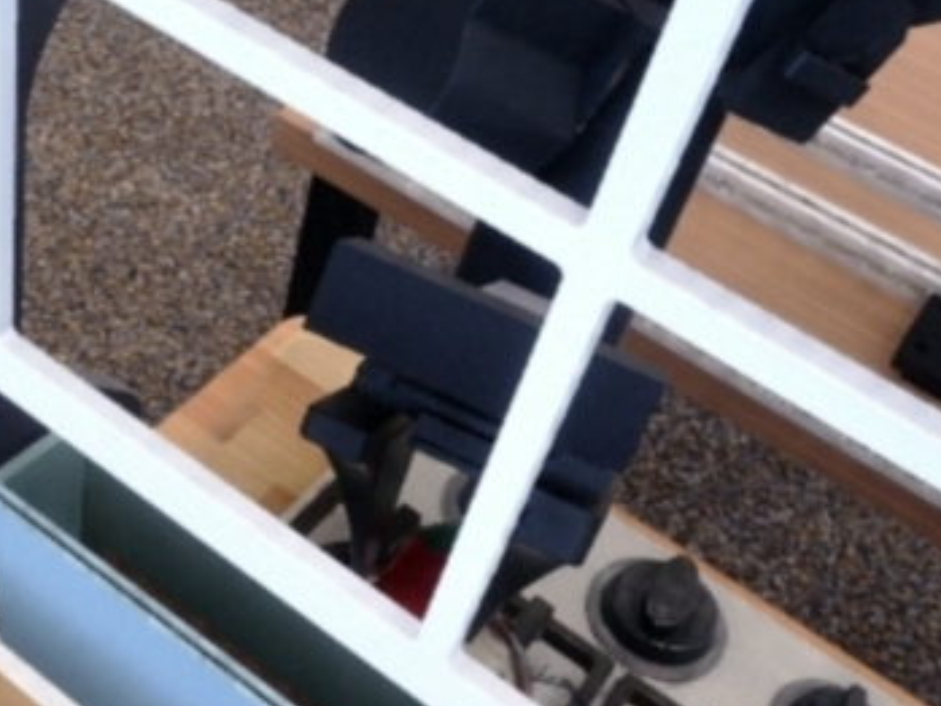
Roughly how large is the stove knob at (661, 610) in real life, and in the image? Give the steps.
Real span ~ 4.7 cm
Endpoints: (601, 610), (717, 610)
Apparent span = 717 - 601 = 116 px
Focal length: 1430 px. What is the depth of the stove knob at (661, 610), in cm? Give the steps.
Distance = focal length * real span / apparent span = 1430 * 4.7 / 116 = 57.9 cm
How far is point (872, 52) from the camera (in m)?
0.383
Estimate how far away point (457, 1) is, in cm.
36.4
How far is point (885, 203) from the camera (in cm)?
82.9
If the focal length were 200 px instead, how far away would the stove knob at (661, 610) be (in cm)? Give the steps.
Distance = focal length * real span / apparent span = 200 * 4.7 / 116 = 8.1 cm
